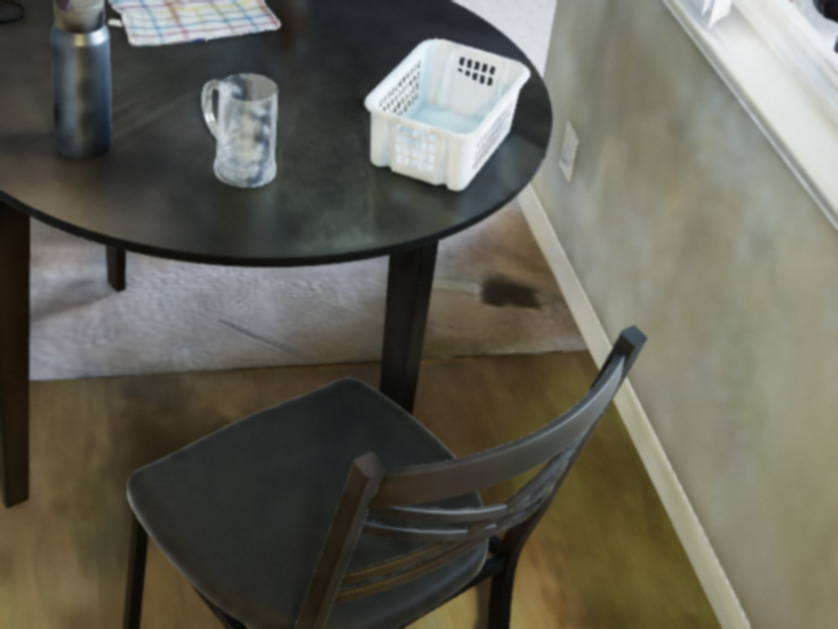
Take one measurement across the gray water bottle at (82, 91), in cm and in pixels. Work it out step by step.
True span ≈ 8.7 cm
Opposite edges: (52, 92), (111, 91)
Span in the image = √((111 − 52)² + (92 − 91)²) = 59 px
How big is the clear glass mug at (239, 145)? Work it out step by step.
True span ≈ 17.3 cm
Opposite edges: (239, 73), (239, 187)
Span in the image = 187 − 73 = 114 px
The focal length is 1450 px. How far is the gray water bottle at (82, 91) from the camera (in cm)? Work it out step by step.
Distance from the camera = focal length × true span / span in the image = 1450 × 8.7 / 59 = 213.8 cm
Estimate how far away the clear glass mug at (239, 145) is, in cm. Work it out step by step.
Distance from the camera = focal length × true span / span in the image = 1450 × 17.3 / 114 = 220.0 cm
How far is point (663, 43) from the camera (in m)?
2.784
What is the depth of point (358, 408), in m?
2.278
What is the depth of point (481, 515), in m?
1.752
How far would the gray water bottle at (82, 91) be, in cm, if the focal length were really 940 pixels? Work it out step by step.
Distance from the camera = focal length × true span / span in the image = 940 × 8.7 / 59 = 138.6 cm
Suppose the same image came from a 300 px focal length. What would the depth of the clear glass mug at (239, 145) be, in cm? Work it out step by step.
Distance from the camera = focal length × true span / span in the image = 300 × 17.3 / 114 = 45.5 cm
